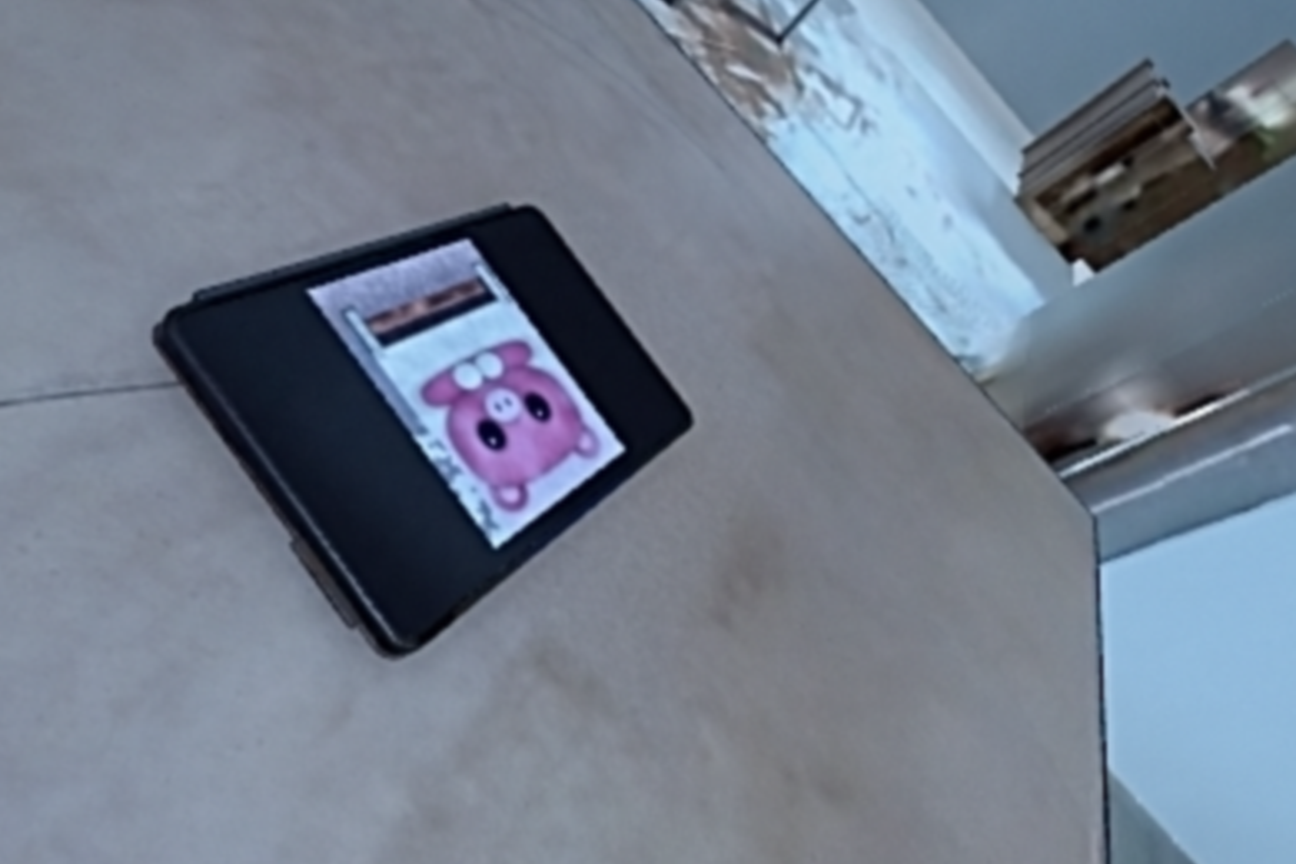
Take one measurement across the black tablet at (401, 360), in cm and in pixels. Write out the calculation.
Physical size ≈ 16.8 cm
Opposite edges: (324, 256), (541, 548)
Size in the image = √((541 - 324)² + (548 - 256)²) = 364 px
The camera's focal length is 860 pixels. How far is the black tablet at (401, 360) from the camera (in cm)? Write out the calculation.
Distance = focal length × physical size / size in the image = 860 × 16.8 / 364 = 39.7 cm
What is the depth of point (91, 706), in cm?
27.2
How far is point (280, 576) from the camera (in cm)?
33.0
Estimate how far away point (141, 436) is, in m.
0.324
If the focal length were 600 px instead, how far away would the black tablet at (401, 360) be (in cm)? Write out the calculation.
Distance = focal length × physical size / size in the image = 600 × 16.8 / 364 = 27.7 cm
